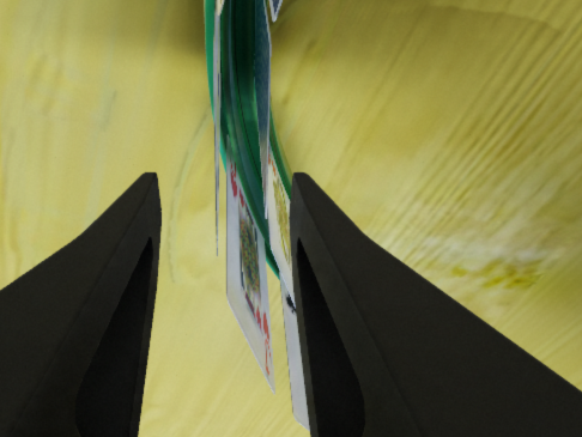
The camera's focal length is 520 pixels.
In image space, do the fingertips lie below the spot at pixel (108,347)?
no
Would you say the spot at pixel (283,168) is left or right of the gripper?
right
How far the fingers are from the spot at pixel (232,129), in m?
0.088
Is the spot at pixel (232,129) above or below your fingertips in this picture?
above
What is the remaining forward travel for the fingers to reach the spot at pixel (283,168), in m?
0.103
